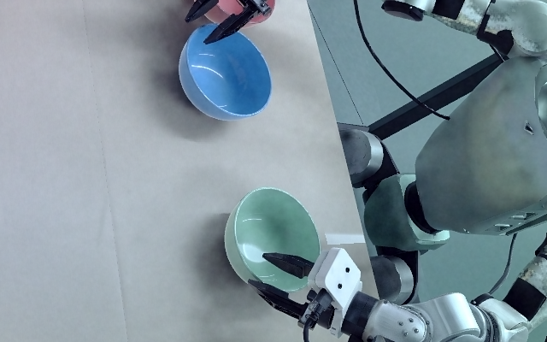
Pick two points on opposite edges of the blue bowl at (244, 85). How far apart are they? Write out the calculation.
Actual size ≈ 13.1 cm
Opposite edges: (188, 38), (261, 111)
Size in the image = √((261 - 188)² + (111 - 38)²) = 103 px
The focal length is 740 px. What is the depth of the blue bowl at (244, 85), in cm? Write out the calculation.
Depth = focal length × actual size / size in the image = 740 × 13.1 / 103 = 94.1 cm
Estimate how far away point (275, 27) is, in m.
1.121
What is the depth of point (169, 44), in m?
0.977
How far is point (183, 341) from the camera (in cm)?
82.8
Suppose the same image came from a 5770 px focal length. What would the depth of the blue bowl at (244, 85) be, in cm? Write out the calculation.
Depth = focal length × actual size / size in the image = 5770 × 13.1 / 103 = 733.9 cm
